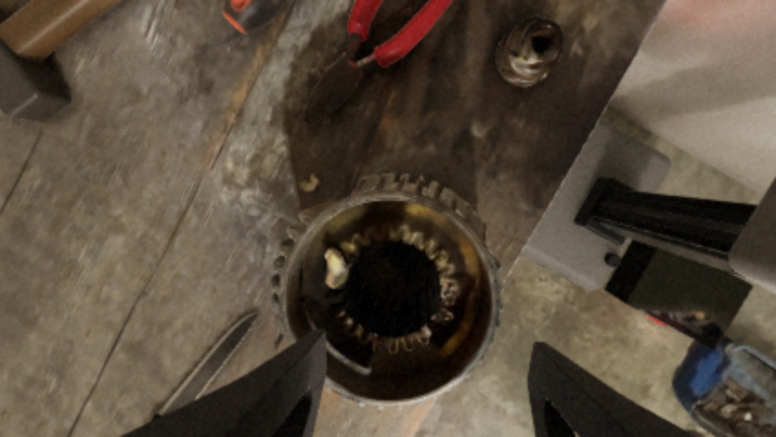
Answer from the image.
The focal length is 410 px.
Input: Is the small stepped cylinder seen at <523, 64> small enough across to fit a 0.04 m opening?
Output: No
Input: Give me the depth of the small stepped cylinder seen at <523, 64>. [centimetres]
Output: 31.4 cm
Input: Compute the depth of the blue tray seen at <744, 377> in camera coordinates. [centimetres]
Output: 144.7 cm
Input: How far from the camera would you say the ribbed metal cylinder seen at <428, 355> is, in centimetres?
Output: 27.3 cm
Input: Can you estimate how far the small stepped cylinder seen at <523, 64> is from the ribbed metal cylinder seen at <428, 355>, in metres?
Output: 0.223 m
